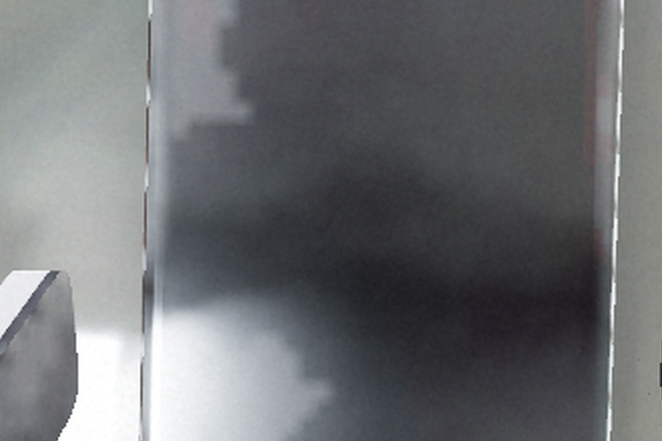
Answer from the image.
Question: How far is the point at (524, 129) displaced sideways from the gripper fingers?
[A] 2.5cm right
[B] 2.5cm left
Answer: A

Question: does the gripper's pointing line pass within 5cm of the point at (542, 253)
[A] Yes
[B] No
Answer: A

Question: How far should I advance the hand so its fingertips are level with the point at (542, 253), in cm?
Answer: 1.5cm

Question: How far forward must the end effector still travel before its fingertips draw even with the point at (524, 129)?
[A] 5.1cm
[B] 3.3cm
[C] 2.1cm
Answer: C

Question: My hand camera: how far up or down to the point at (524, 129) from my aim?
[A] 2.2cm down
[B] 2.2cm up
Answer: B

